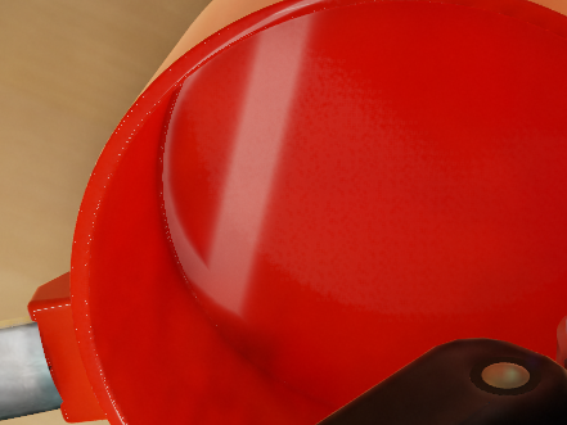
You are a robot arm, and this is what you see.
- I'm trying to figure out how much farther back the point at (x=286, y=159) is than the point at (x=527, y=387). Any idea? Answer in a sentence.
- With the point at (x=527, y=387) set to zero depth, the point at (x=286, y=159) sits at 7.0 centimeters.
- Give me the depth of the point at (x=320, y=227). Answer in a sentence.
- The camera is separated from the point at (x=320, y=227) by 19.1 centimeters.
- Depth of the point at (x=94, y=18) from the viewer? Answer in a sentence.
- In camera coordinates, the point at (x=94, y=18) has a depth of 20.9 centimeters.
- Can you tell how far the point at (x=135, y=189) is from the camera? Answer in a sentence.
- The camera sees the point at (x=135, y=189) at a depth of 17.8 centimeters.
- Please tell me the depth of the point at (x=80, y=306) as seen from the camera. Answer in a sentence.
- The camera is separated from the point at (x=80, y=306) by 16.2 centimeters.
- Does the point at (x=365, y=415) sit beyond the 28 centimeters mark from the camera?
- No.
